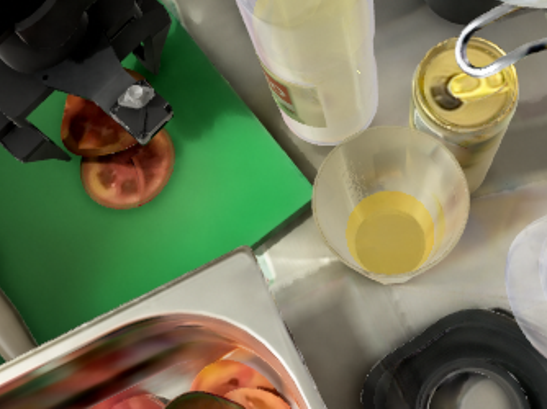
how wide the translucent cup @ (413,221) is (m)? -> ~0.084 meters
